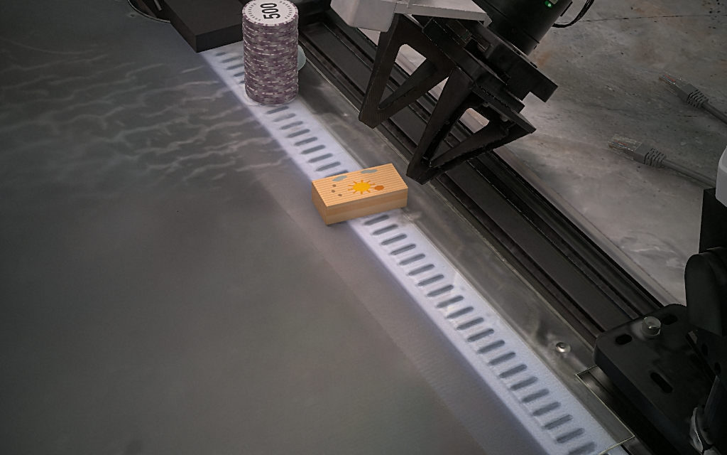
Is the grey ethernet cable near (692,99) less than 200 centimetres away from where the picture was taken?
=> Yes
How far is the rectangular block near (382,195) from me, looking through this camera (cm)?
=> 81.5
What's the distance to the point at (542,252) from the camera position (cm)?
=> 80.4
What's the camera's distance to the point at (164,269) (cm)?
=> 77.6
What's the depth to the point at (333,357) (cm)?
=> 72.3
